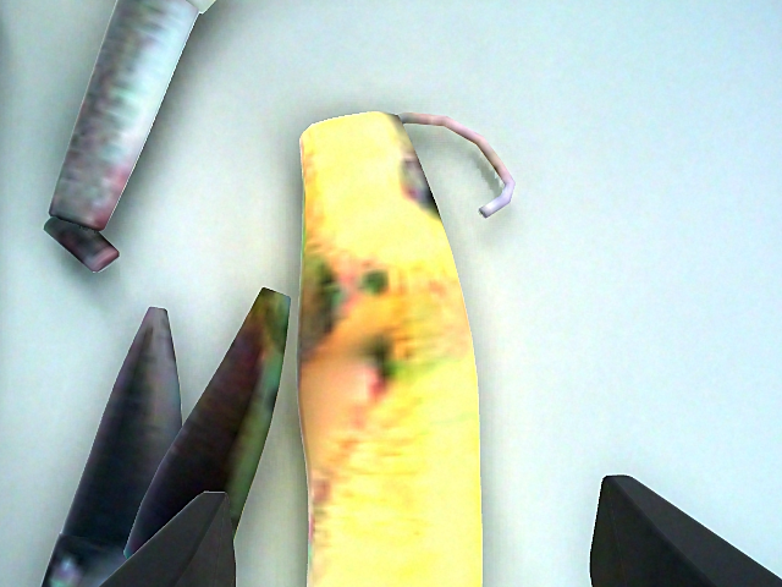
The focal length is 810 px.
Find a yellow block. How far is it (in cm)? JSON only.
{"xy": [408, 516], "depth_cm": 10.5}
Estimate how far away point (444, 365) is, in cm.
10.7
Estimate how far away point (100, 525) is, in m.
0.109
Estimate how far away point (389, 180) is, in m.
0.111
